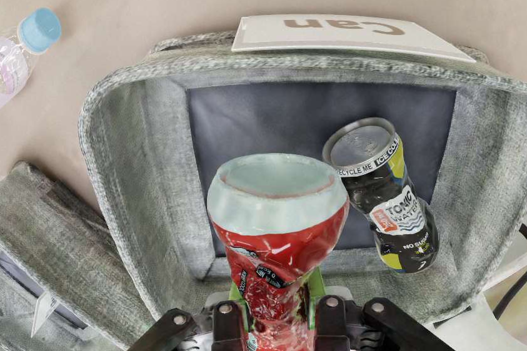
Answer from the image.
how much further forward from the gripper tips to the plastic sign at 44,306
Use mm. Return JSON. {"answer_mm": 59}
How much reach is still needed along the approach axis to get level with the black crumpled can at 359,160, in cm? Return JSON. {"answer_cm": 4.1}
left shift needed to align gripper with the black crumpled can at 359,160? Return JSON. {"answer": false}
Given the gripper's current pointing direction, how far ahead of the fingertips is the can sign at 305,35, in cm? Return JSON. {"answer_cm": 1.4}
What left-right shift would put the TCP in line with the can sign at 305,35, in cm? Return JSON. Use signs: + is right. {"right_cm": 1.4}
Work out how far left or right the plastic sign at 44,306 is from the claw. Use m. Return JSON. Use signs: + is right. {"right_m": -0.256}
